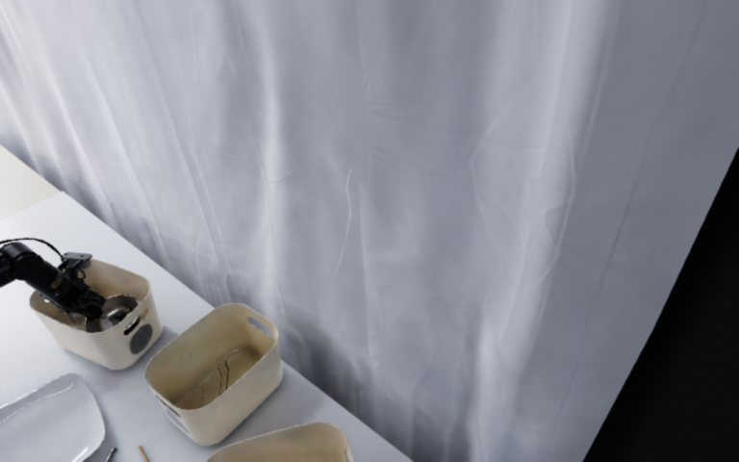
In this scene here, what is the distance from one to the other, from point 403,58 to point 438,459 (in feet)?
2.797

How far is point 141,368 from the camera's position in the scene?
4.077 feet

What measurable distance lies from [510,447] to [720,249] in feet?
1.575

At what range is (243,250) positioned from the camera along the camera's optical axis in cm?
126.7

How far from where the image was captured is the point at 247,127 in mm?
986

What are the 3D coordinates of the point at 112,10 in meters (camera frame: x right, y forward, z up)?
(-0.504, 1.088, 0.433)

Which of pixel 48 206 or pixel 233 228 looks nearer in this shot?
pixel 233 228

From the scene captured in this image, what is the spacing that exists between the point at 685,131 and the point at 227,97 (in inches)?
28.32

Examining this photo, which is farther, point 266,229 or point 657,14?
point 266,229

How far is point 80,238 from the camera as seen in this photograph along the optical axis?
5.230 ft

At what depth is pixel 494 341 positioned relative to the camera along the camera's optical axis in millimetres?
823

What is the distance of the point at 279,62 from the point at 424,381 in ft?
2.019

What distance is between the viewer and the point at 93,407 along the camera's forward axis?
1.155m

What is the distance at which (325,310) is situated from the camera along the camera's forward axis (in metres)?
1.134

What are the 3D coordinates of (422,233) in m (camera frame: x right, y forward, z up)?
(0.079, 0.826, -0.004)

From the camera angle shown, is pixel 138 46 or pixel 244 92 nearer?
pixel 244 92

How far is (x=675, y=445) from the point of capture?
0.821 meters

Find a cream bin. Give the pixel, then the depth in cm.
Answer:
(207, 397), 117.5 cm
